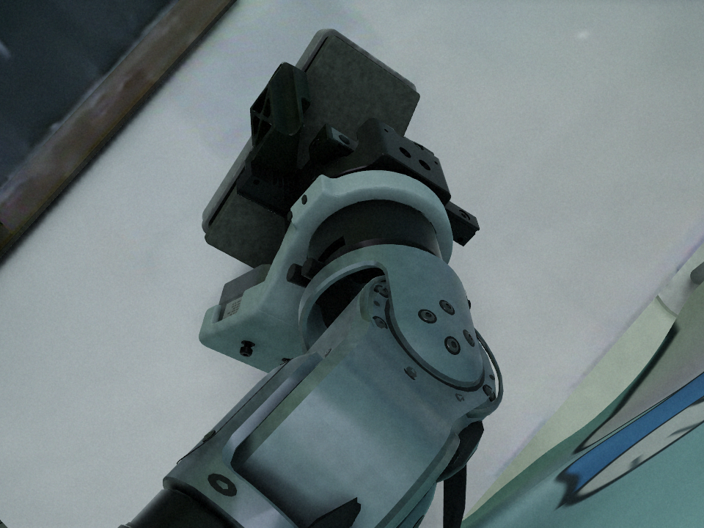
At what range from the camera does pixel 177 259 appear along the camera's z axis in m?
0.556

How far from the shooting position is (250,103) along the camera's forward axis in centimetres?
58.1

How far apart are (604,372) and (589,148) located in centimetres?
76.3

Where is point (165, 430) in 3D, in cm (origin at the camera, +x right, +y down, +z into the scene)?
(-9.8, 8.8, 53.2)

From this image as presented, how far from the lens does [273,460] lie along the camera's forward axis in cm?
25.9

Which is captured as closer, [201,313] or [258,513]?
[258,513]

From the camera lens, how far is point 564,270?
0.554 meters

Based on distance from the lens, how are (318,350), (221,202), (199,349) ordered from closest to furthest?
(318,350) → (221,202) → (199,349)

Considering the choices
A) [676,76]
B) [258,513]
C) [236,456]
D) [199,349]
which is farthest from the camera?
[676,76]

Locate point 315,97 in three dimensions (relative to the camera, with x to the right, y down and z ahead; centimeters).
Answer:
(-1.6, -7.3, 44.4)

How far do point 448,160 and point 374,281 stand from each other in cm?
26.1

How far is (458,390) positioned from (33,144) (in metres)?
0.349

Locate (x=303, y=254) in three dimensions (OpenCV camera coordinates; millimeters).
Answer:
(-18, -3, 378)

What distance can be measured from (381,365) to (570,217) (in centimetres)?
30.6

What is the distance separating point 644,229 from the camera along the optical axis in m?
0.560

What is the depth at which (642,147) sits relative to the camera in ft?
1.879

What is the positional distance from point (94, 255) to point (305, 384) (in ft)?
1.058

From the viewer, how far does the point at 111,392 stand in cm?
53.7

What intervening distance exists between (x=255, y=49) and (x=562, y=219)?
0.203m

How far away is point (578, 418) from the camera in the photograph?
4.159 feet

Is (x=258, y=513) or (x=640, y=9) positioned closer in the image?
(x=258, y=513)

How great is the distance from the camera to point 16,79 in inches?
22.66
